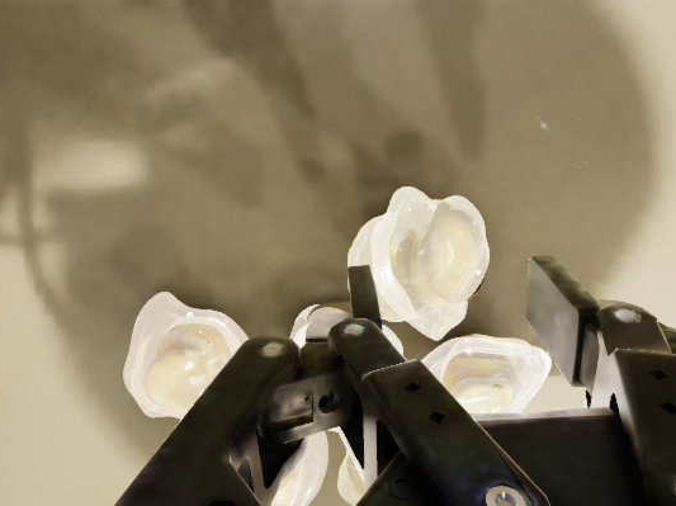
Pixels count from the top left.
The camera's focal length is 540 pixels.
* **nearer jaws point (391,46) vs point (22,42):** point (391,46)
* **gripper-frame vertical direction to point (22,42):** up
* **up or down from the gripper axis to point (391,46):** up
